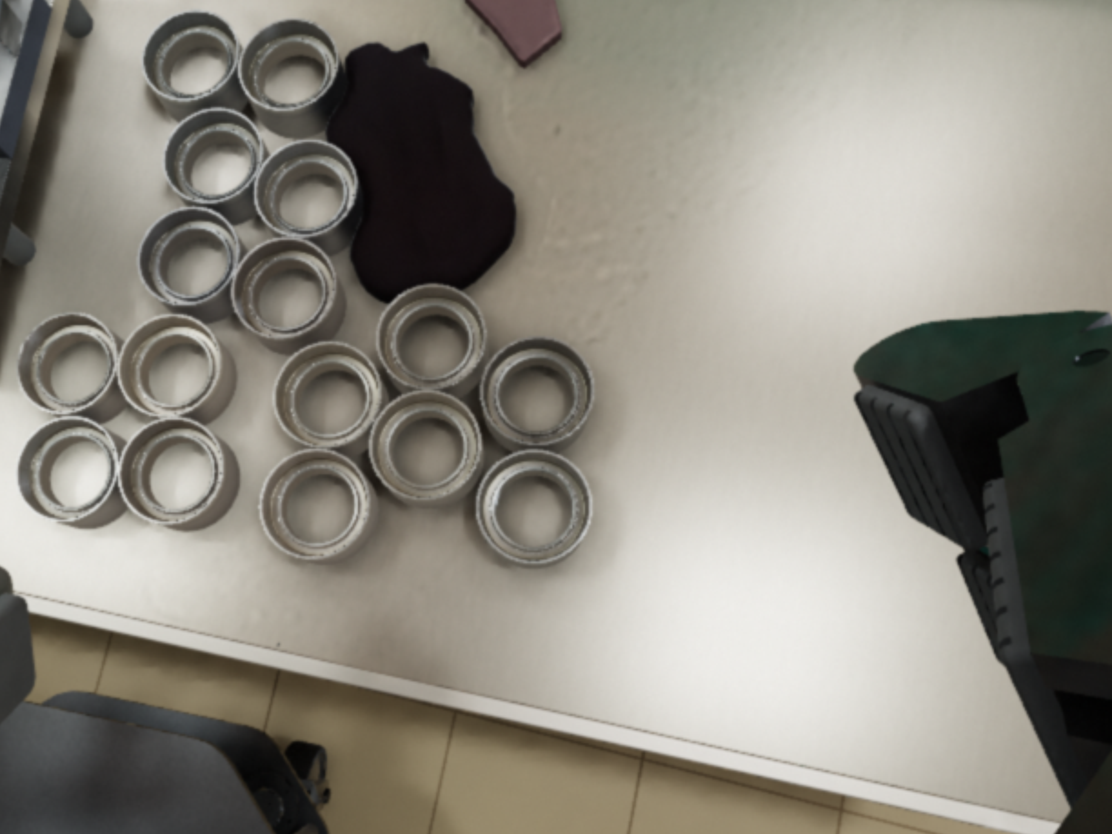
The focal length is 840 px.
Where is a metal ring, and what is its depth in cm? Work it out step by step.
Pixel: (489, 527)
Edges: (534, 449), (534, 568)
Apparent size = 568 - 449 = 119 px
Physical size ≈ 7.3 cm
Depth = focal length × physical size / apparent size = 840 × 7.3 / 119 = 51.5 cm
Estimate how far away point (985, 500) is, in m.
0.08
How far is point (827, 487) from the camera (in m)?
0.53
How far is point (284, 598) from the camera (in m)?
0.55
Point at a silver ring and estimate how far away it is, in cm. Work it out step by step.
Pixel: (135, 455)
Edges: (129, 442), (228, 509)
Apparent size = √((228 - 129)² + (509 - 442)²) = 120 px
Physical size ≈ 7.6 cm
Depth = focal length × physical size / apparent size = 840 × 7.6 / 120 = 53.2 cm
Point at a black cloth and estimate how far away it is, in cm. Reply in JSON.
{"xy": [436, 217], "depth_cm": 56.2}
